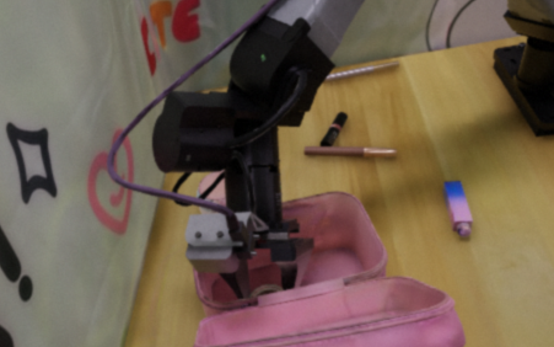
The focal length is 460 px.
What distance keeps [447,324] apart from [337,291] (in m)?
0.122

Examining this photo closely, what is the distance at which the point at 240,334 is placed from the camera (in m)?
0.429

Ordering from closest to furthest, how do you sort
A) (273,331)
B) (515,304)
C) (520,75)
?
(273,331) → (515,304) → (520,75)

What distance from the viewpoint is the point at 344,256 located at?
1.931 feet

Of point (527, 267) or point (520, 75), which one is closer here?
point (527, 267)

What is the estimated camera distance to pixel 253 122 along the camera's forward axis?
0.458 metres

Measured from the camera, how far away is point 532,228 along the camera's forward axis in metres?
0.602

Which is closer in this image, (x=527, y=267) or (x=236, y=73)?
(x=236, y=73)

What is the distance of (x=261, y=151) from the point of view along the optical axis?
1.504ft

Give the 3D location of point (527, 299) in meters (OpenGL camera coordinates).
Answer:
(0.246, -0.135, -0.533)

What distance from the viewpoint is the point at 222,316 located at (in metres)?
0.427

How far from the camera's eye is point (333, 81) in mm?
893

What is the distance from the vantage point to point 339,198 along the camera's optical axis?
0.543m

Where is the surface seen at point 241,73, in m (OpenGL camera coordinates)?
(-0.040, 0.092, -0.450)

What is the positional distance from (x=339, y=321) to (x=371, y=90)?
0.506 meters

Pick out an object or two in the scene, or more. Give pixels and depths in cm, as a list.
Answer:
- blue pink gradient lipstick (453, 192): 63.1 cm
- pink makeup case (409, 325): 33.2 cm

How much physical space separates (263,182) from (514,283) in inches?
11.63

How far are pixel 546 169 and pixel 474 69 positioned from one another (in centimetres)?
24.7
